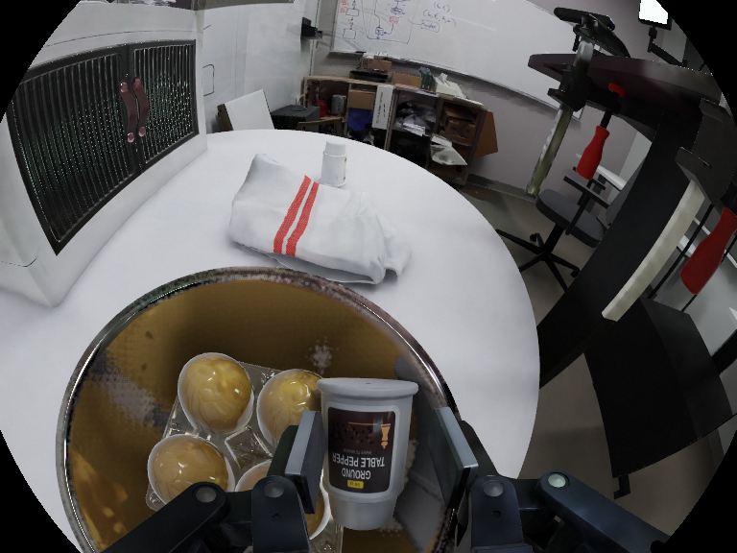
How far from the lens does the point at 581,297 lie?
27.1cm

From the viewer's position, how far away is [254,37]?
2.963 feet

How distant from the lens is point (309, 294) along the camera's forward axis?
15.2cm

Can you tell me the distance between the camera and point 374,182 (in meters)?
0.441

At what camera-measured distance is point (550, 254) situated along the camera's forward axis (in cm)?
151.9

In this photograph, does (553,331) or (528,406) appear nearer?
(528,406)

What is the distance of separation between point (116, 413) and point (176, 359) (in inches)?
2.18

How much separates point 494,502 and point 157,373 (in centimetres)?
18.3

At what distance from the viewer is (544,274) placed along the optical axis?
1602 mm

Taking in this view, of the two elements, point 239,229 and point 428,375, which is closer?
point 428,375

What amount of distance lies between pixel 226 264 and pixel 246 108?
118.1cm

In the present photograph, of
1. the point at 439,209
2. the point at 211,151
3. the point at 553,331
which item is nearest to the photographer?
the point at 553,331

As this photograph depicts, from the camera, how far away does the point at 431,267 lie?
301 mm

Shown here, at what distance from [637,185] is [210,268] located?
1.529ft

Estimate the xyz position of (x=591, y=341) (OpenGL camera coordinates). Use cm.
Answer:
(27.4, -8.0, -25.3)

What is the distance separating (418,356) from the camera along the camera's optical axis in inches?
4.95

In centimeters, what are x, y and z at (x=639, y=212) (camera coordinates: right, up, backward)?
(28.4, 6.7, -18.2)
